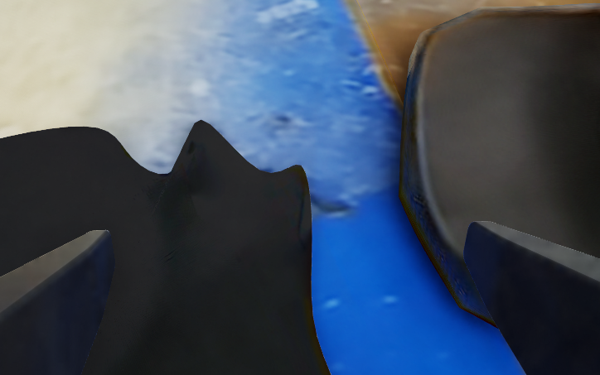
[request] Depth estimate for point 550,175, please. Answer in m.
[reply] around 0.166 m
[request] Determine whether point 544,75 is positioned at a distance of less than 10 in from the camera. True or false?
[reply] true
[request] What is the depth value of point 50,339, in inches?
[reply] around 2.9 in
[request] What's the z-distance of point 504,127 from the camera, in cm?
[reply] around 17.2 cm
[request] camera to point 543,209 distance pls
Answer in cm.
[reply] around 16.5 cm
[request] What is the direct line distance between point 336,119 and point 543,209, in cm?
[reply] around 7.9 cm
